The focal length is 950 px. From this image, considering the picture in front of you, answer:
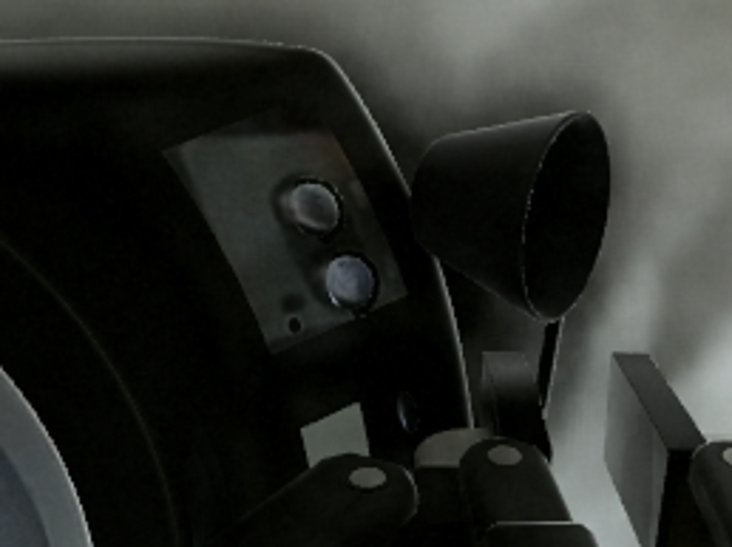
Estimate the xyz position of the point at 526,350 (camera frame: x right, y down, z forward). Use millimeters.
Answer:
(31, 15, 183)

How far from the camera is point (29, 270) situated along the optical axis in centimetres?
16.3

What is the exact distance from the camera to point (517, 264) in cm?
14.3

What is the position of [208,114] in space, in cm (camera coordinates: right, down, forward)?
(-2.5, -2.5, 15.2)

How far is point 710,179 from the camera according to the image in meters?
0.163

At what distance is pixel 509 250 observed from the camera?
0.143 metres

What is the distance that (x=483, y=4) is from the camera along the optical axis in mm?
167

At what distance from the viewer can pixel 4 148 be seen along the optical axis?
152 millimetres

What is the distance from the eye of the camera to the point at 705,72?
158 millimetres

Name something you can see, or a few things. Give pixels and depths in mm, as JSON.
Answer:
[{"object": "small black utensil", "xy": [486, 213], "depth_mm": 146}]

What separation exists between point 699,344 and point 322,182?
0.248ft

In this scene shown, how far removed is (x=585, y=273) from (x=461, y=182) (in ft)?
0.107

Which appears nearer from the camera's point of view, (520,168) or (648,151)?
(520,168)

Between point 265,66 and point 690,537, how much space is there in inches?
3.90

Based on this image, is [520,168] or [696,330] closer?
[520,168]

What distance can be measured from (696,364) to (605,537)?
0.137 feet

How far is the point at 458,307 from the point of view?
18.5 centimetres
